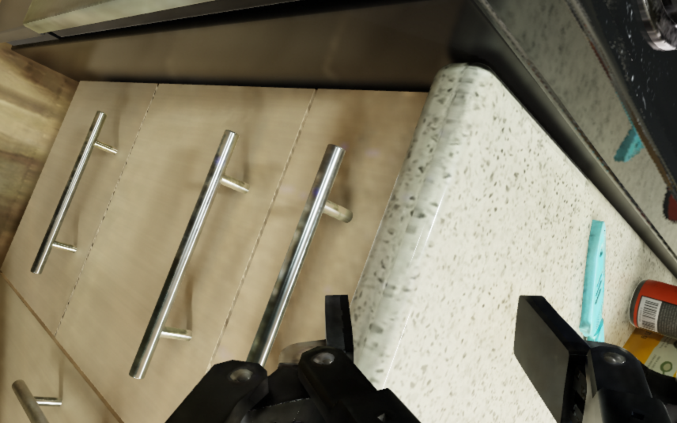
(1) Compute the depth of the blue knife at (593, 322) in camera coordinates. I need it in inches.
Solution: About 16.9 in from the camera.
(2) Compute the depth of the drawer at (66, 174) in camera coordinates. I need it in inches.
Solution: About 28.9 in.
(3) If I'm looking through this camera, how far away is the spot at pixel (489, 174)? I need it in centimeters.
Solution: It's 29.0 cm away.
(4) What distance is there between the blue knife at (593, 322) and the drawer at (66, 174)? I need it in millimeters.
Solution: Around 685 mm, point to point.
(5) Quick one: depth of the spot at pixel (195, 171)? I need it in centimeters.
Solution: Roughly 49.7 cm.
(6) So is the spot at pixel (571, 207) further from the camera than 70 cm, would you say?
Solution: nope
